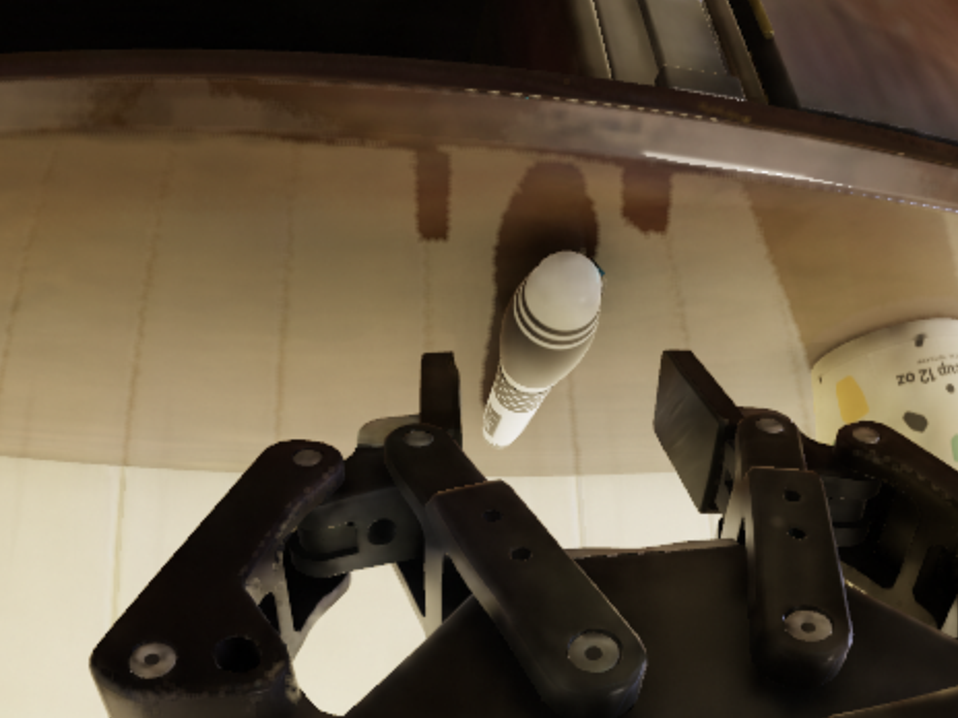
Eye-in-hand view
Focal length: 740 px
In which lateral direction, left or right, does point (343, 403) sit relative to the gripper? Confirmed: left.
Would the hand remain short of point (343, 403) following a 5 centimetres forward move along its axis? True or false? True.
